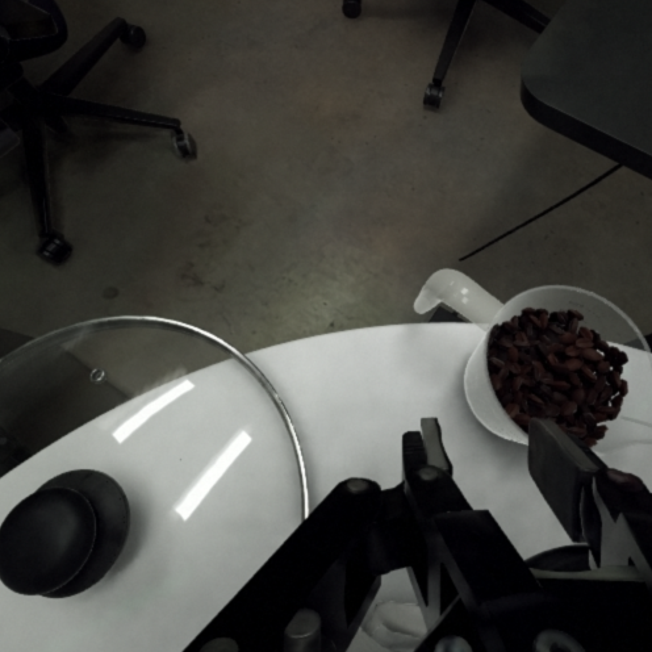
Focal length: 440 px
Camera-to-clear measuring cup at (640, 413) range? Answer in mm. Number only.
201
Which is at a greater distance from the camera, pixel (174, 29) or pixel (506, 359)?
pixel (174, 29)
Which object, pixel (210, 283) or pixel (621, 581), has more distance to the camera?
pixel (210, 283)
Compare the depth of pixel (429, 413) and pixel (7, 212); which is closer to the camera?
pixel (429, 413)
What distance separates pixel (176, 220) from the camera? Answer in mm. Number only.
1127
